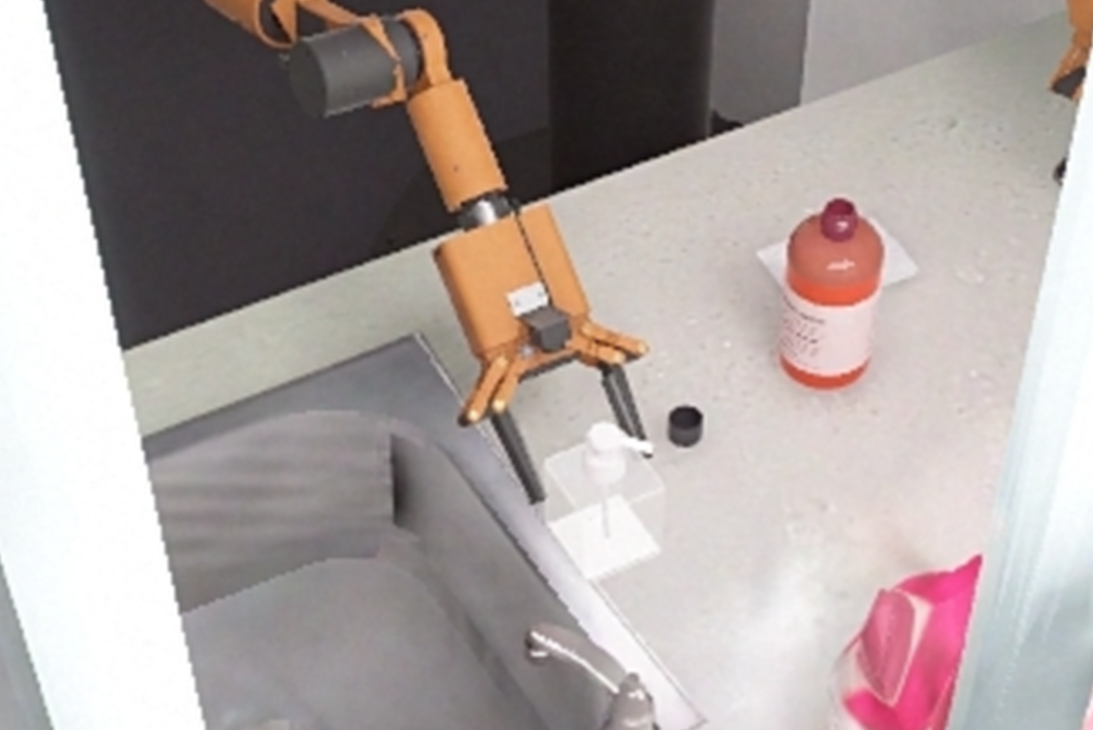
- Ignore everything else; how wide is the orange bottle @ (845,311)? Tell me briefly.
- roughly 0.07 m
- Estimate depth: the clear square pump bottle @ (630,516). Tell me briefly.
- Roughly 1.56 m from the viewpoint.
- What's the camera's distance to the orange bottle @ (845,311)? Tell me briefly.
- Looks like 1.64 m.
